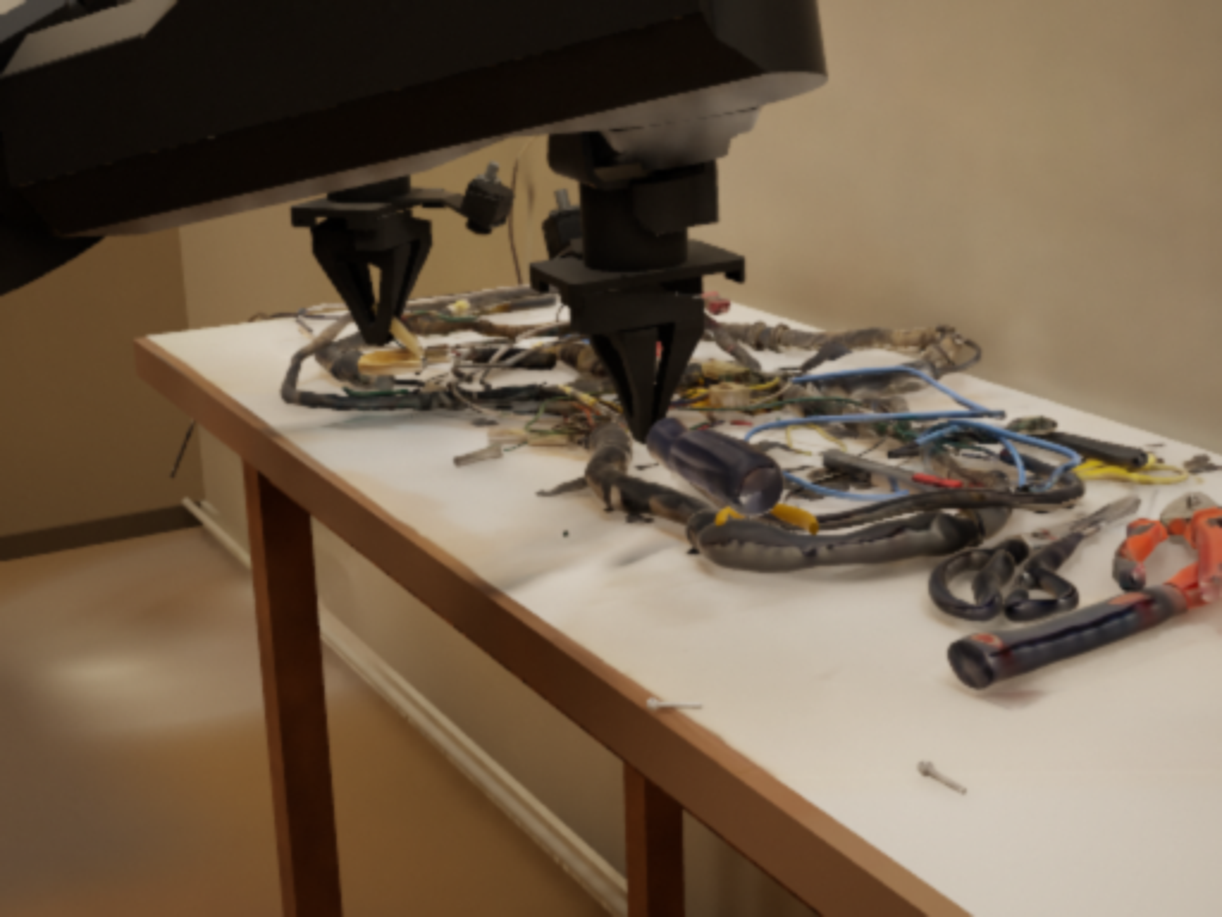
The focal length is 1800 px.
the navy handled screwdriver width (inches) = 1.1
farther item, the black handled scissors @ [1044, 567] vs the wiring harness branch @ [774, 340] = wiring harness branch
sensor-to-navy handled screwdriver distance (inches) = 35.4
